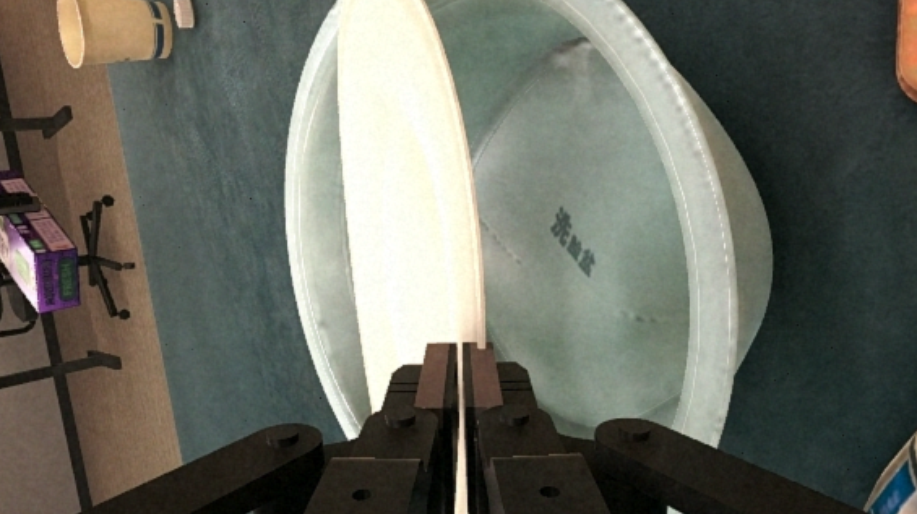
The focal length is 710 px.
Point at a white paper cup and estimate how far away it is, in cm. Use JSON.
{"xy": [129, 39], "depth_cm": 65.8}
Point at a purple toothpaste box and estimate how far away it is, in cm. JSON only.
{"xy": [36, 266], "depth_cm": 60.6}
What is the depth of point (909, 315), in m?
0.24
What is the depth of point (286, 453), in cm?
10.6
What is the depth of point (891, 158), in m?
0.24
